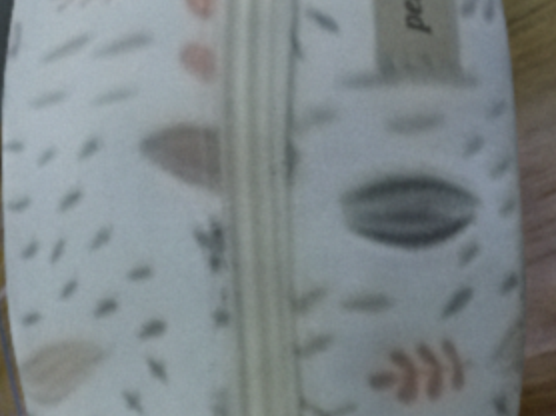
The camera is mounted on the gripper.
How far does pixel (395, 259) lie from the point of view of this shot? Answer in a sentence. Answer: It's about 75 mm away.
Looking at this photo, what's the depth of pixel (241, 183)? Answer in a sentence. Answer: I'd say 73 mm.
Pixel (543, 397) is it farther from camera than pixel (263, 69)? Return a boolean. Answer: True
Estimate the camera's range to pixel (453, 53). Tell me briefly. Answer: Looks like 75 mm.
For the log: distance between pixel (543, 397) and pixel (241, 183)? Tell me briefly. Answer: Somewhere around 167 mm.
How far from the camera would you say pixel (287, 221) is? Tell me briefly. Answer: 73 mm or so.
Tell me the distance from the viewpoint to pixel (157, 289). Answer in a sentence. Answer: I'd estimate 73 mm.
